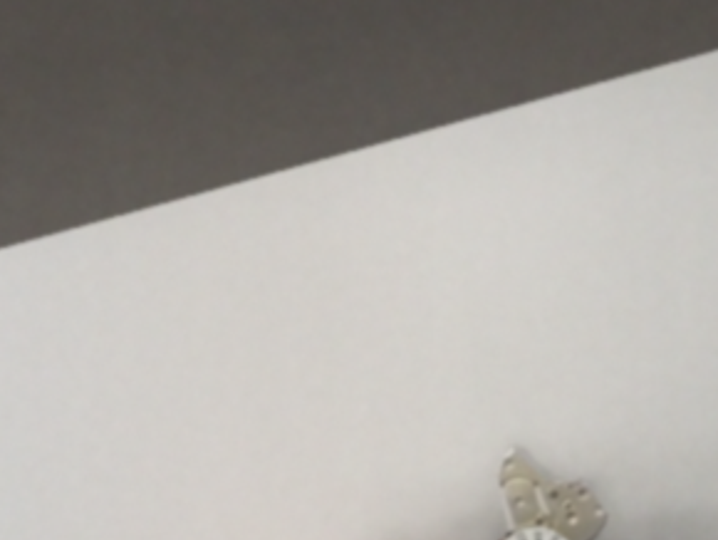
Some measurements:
<question>depth from camera for the train bridge at (x=575, y=511)
Answer in a sentence.</question>
<answer>In camera coordinates, the train bridge at (x=575, y=511) has a depth of 194 millimeters.</answer>
<question>Give me the range from the camera to point (x=528, y=479). Answer in a sentence.</question>
<answer>In this image, the depth of point (x=528, y=479) is roughly 196 millimeters.</answer>
<question>Find the depth of point (x=592, y=513). Answer in a sentence.</question>
<answer>Point (x=592, y=513) has a depth from the camera of 194 millimeters.</answer>
<question>How far back from the lens is point (x=506, y=469)? Answer in a sentence.</question>
<answer>The camera is separated from point (x=506, y=469) by 196 millimeters.</answer>
